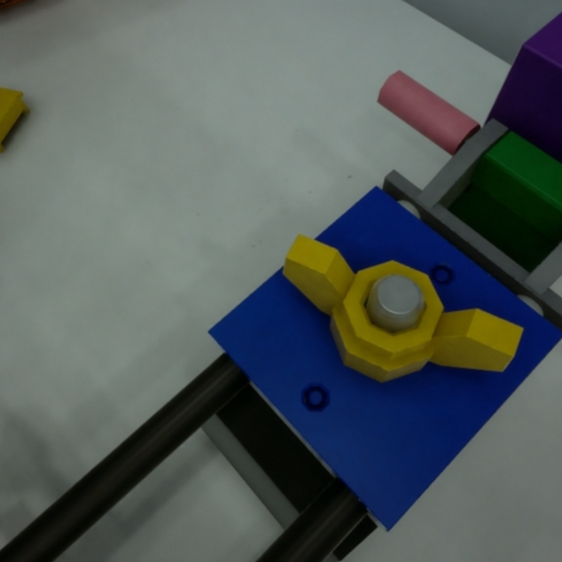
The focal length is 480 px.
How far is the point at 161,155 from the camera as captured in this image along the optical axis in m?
0.329

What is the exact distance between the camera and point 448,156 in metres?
0.318

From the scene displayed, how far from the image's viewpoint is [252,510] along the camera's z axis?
0.234 meters

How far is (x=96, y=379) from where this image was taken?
0.869 feet

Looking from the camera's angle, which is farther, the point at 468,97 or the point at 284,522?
the point at 468,97

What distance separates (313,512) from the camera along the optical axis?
15.5 centimetres

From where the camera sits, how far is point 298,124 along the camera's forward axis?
0.335 m

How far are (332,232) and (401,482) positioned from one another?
9.2cm

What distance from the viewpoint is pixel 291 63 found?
360 millimetres

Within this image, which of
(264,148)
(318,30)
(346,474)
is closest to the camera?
(346,474)

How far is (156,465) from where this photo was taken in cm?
16.8

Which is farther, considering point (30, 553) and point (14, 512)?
point (14, 512)

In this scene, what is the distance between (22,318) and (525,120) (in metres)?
0.281

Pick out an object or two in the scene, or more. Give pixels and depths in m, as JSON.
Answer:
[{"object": "rod", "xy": [50, 544], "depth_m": 0.155}, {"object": "pin", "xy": [397, 89], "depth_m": 0.208}, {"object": "wing nut", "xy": [347, 313], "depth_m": 0.146}]

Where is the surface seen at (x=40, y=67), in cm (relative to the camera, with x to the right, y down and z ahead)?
(-18.6, -16.5, 37.1)

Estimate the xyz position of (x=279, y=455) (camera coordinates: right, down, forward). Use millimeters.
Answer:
(-1, 73, 201)

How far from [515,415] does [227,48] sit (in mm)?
322

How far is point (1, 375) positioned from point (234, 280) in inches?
5.53
